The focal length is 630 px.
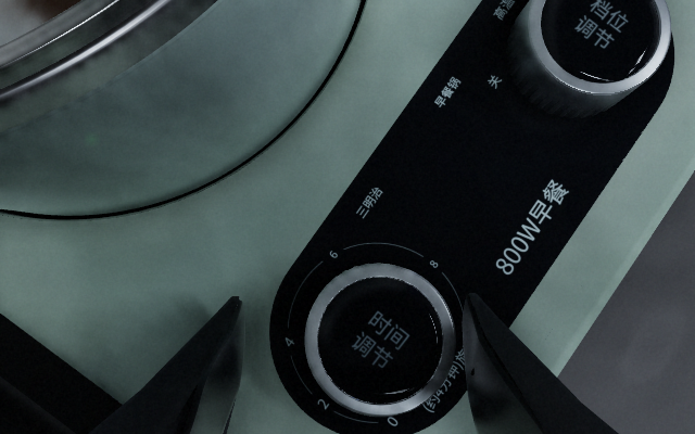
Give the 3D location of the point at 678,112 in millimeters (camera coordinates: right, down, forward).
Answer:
(83, -26, 158)

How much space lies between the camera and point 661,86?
0.158 meters

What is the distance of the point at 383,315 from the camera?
0.436ft

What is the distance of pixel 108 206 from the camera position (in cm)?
14.8

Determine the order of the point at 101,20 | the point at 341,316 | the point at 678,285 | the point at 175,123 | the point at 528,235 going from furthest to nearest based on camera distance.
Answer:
the point at 678,285 > the point at 528,235 > the point at 341,316 > the point at 175,123 > the point at 101,20

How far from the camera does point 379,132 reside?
158mm

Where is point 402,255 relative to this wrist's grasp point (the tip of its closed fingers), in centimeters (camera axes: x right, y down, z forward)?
(1.2, -1.3, 1.0)

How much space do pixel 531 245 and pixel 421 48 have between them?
5.7cm

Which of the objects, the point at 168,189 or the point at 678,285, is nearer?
the point at 168,189

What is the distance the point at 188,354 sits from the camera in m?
0.119

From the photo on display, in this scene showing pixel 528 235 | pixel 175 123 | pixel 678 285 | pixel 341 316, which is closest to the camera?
pixel 175 123

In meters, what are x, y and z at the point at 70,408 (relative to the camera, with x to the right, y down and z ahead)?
(-0.066, 0.046, 0.151)

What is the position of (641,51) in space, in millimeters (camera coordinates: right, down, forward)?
(65, -37, 139)

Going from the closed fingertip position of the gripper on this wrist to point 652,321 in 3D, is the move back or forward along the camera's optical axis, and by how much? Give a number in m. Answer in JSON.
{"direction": "forward", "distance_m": 0.064}

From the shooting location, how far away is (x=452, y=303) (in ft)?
0.504

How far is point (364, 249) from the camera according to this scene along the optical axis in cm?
15.5

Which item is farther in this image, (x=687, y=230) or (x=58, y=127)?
(x=687, y=230)

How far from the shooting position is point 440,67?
0.159m

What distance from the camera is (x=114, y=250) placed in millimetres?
156

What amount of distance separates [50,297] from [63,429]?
0.032 metres

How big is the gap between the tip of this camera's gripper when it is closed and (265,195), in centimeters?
3.8

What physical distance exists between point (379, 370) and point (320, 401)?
2.7 centimetres

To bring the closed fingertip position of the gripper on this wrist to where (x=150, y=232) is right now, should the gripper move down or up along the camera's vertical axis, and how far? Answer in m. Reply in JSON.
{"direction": "up", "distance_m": 0.019}

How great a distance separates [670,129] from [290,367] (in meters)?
0.111

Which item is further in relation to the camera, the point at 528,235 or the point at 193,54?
the point at 528,235

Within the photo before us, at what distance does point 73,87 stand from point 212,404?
0.216ft

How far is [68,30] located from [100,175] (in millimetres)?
51
